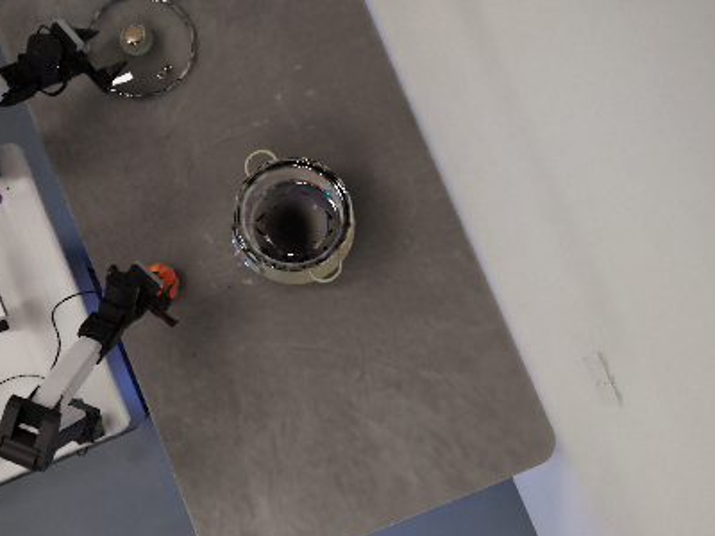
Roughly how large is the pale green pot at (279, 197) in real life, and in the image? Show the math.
True span ≈ 25.5 cm
Opposite edges: (281, 282), (306, 159)
Apparent span = √((306 - 281)² + (282 - 159)²) = 126 px
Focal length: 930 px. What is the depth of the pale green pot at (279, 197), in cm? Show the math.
Depth = focal length · true span / apparent span = 930 · 25.5 / 126 = 188.2 cm
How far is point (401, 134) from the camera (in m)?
2.03
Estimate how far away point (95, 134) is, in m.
2.00
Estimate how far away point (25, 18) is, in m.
2.02
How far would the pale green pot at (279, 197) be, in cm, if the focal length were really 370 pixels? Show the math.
Depth = focal length · true span / apparent span = 370 · 25.5 / 126 = 74.9 cm
